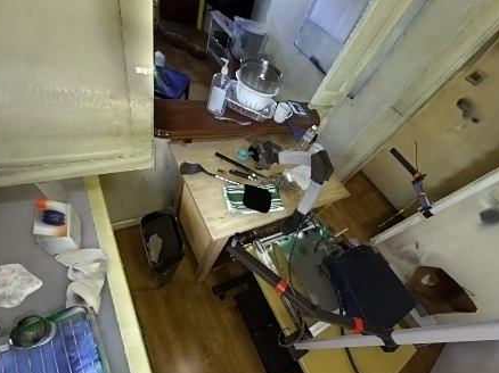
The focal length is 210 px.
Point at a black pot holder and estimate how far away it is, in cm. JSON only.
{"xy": [255, 196], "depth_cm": 115.3}
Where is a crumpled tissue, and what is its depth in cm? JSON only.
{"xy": [82, 293], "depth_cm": 68.3}
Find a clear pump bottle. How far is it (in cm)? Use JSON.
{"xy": [221, 79], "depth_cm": 105.9}
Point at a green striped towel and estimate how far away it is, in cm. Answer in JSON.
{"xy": [237, 193], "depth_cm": 113.0}
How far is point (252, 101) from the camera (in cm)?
122.5
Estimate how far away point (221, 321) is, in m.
1.656
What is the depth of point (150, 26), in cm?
38.6
